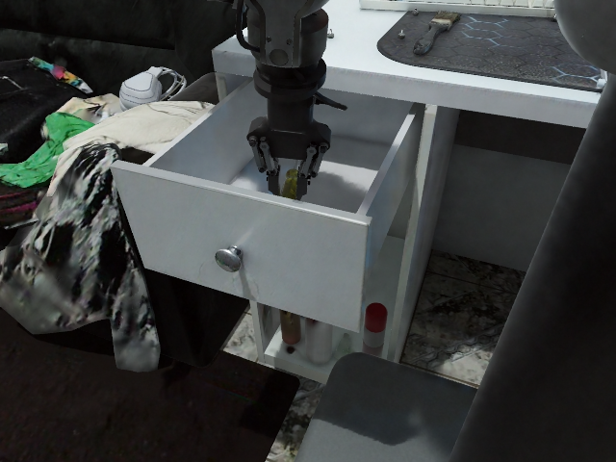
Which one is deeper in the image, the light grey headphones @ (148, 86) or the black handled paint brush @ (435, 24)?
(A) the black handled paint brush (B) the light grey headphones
(B) the light grey headphones
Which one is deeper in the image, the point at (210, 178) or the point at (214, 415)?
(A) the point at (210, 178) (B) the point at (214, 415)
(B) the point at (214, 415)
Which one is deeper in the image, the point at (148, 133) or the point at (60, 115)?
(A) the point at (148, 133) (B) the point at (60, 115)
(B) the point at (60, 115)
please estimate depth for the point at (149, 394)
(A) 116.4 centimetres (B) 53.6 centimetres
(A) 116.4 centimetres
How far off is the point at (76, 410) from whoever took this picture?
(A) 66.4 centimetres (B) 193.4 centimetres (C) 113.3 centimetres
(C) 113.3 centimetres
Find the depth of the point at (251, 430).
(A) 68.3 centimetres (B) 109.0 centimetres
(B) 109.0 centimetres
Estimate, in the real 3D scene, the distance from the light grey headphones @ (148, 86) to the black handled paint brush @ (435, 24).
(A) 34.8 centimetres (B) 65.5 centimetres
(B) 65.5 centimetres
